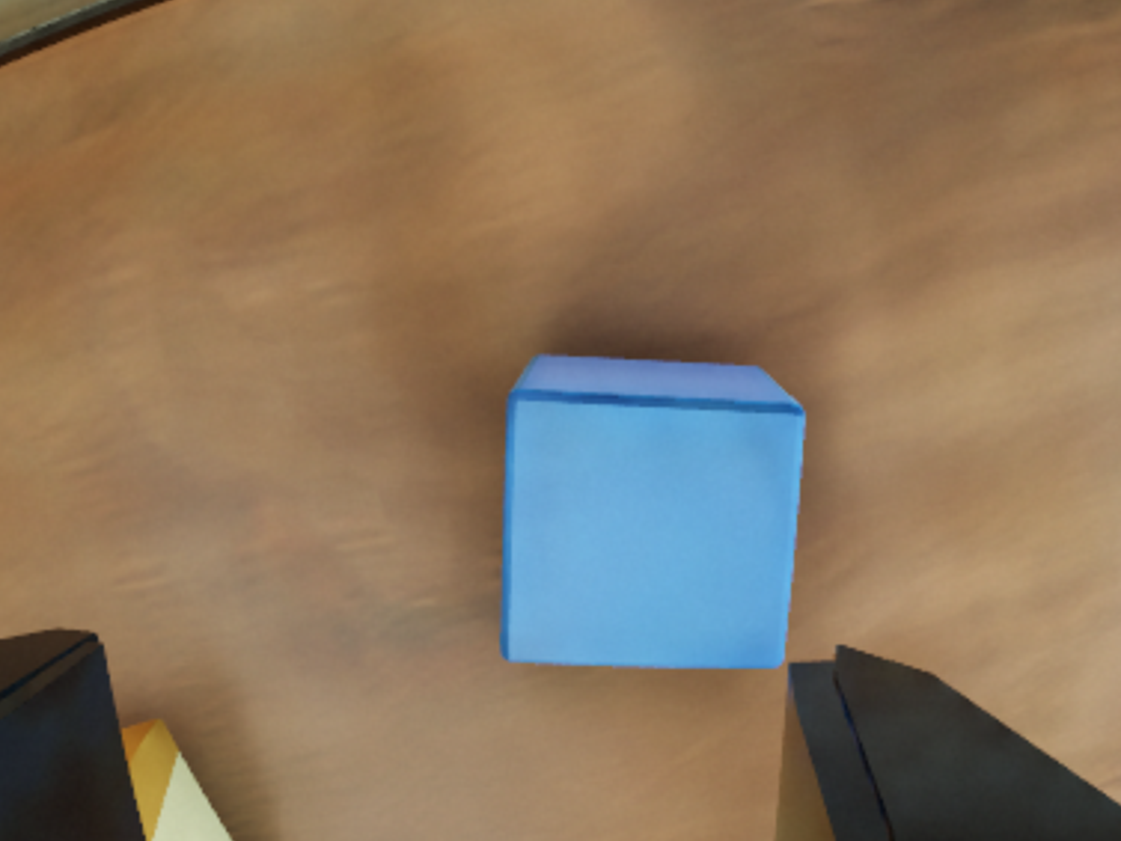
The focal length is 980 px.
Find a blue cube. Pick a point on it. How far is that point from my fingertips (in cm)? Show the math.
Where the fingertips would meet: pixel (437, 750), depth ≈ 7.3 cm
Blue cube: pixel (661, 509), depth ≈ 9.6 cm
Forward = object depth − fingertip depth = 9.6 − 7.3 = 2.3 cm
Right of the fingertips ≈ 1.9 cm
Down from the fingertips ≈ -1.6 cm
Distance = √(forward² + right² + down²) = √(2.3² + 1.9² + (-1.6)²) = 3.4 cm
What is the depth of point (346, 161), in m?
0.12
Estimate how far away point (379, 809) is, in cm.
13.3
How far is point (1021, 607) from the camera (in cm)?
12.9
